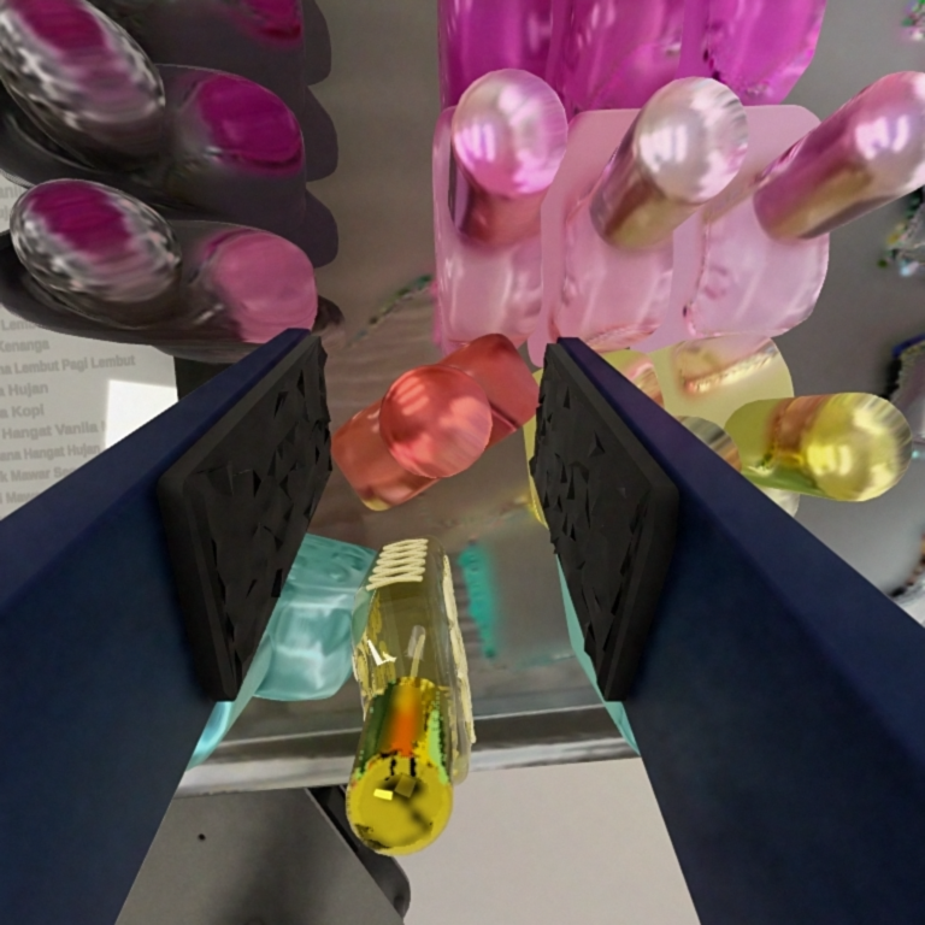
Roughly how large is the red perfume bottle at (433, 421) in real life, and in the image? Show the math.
Actual span ≈ 5.5 cm
Opposite edges: (345, 477), (525, 363)
Span in the image = √((525 - 345)² + (477 - 363)²) = 213 px
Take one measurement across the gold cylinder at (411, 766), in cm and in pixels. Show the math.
Actual span ≈ 2.0 cm
Opposite edges: (353, 766), (452, 766)
Span in the image = 452 - 353 = 99 px
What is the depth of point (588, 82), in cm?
13.2
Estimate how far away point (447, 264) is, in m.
0.128
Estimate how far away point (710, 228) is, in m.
0.140
